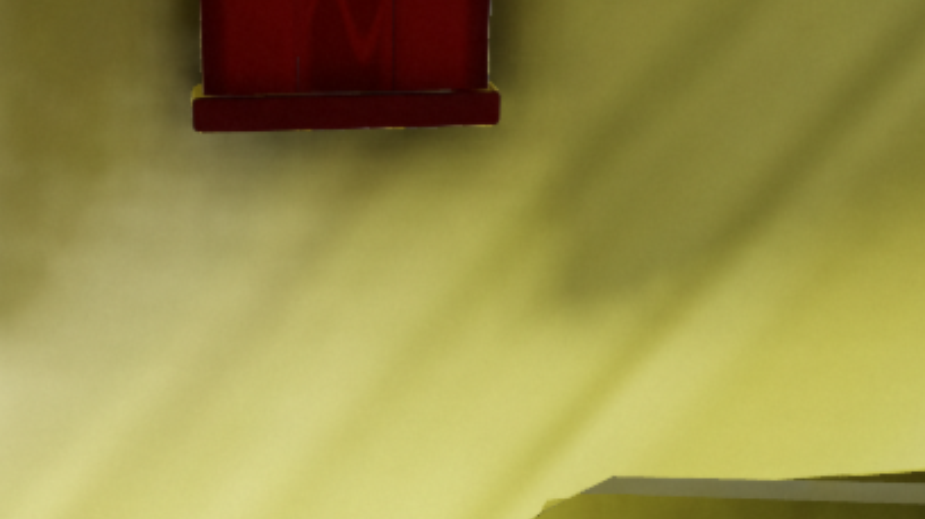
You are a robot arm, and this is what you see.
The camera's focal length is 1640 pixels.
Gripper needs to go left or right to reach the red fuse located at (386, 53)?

right

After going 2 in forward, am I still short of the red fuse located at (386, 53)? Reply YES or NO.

NO

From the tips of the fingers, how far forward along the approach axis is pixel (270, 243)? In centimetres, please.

2.9 cm

